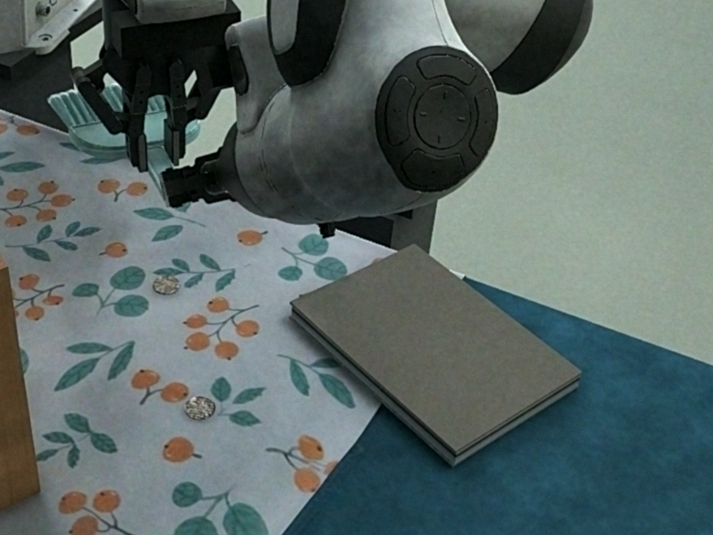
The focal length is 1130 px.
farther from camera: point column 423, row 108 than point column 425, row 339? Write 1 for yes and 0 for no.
0

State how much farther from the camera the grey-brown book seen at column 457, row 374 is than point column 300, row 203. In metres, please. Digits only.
0.299

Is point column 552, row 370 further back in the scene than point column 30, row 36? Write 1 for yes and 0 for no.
0

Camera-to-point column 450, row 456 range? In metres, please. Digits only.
0.894

